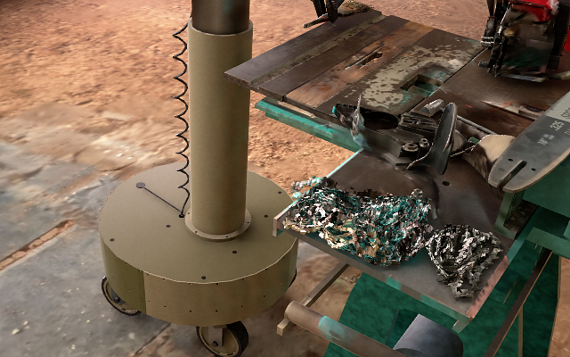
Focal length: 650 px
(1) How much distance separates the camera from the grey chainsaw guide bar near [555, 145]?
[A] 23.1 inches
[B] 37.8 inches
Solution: [B] 37.8 inches
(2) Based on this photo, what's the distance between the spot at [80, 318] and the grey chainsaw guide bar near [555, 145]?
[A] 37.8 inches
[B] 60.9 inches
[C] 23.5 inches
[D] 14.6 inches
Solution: [B] 60.9 inches
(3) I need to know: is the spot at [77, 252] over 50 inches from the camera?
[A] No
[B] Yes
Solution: [B] Yes
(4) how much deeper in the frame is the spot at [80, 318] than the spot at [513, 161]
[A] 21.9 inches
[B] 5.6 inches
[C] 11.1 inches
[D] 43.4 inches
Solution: [D] 43.4 inches
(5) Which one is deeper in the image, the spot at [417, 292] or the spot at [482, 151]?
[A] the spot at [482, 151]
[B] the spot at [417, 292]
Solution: [A] the spot at [482, 151]
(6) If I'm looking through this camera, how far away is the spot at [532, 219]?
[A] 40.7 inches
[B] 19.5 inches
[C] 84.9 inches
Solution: [A] 40.7 inches
